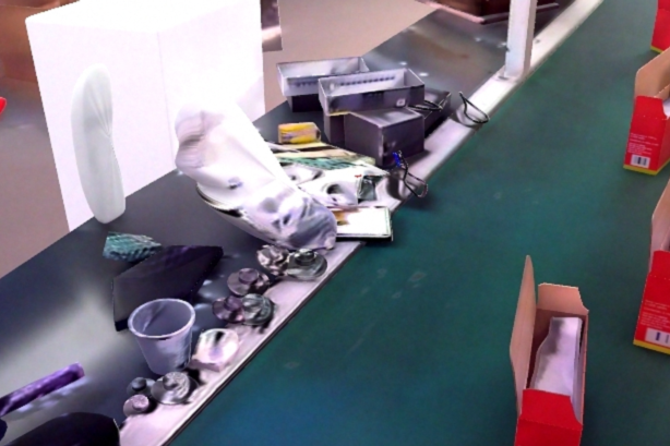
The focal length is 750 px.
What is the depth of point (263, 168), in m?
0.96
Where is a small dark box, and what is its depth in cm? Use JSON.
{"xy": [385, 123], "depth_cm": 111.2}
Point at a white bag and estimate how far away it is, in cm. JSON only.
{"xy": [253, 177], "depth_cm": 94.6}
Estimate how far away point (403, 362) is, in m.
0.75
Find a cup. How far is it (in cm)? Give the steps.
Position in the image: (152, 325)
Endpoints: (161, 298), (161, 374)
Size in the image = 374 - 298 = 76 px
Actual size ≈ 7.7 cm
Distance = focal length * actual size / size in the image = 750 * 7.7 / 76 = 76.0 cm
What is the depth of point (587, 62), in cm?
148.2
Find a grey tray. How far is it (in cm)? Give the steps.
Position in the image: (358, 89)
Endpoints: (318, 97), (424, 84)
Size in the image = sqrt((424 - 318)^2 + (97 - 84)^2) = 107 px
Actual size ≈ 16.4 cm
Distance = focal length * actual size / size in the image = 750 * 16.4 / 107 = 115.0 cm
